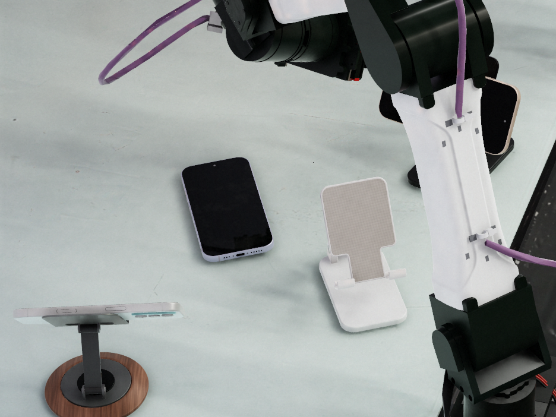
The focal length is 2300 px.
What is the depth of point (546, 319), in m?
2.153
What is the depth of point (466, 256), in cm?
191.4
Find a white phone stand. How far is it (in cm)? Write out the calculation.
Location: (360, 229)
Edges: (345, 182), (374, 328)
Size in the image = √((374 - 345)² + (328 - 182)²) = 149 px
Actual size ≈ 13.9 cm
Depth = focal length · actual size / size in the image = 2300 · 13.9 / 149 = 214.6 cm
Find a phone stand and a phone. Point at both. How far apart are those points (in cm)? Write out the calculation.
Phone stand: pixel (125, 384), depth ≈ 208.9 cm
Phone: pixel (237, 201), depth ≈ 228.9 cm
Gap across the image ≈ 19.2 cm
Depth gap = 228.9 - 208.9 = 20.0 cm
Distance = √(gap across the image² + depth gap²) = √(19.2² + 20.0²) = 27.7 cm
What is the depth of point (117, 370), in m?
2.104
